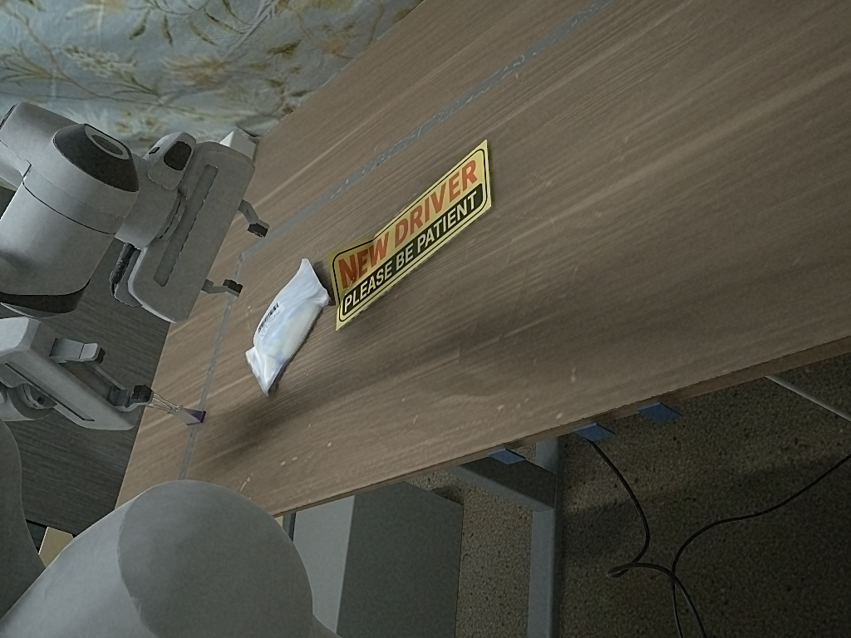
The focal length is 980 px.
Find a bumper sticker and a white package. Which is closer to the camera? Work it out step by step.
Bumper sticker: pixel (430, 217), depth ~ 109.8 cm
White package: pixel (274, 348), depth ~ 122.4 cm
Comparison: 109.8 < 122.4
Answer: bumper sticker
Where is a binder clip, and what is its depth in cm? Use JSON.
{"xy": [189, 416], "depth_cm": 136.8}
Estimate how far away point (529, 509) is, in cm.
215.2
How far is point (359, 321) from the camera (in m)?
1.136
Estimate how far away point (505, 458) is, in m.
0.853
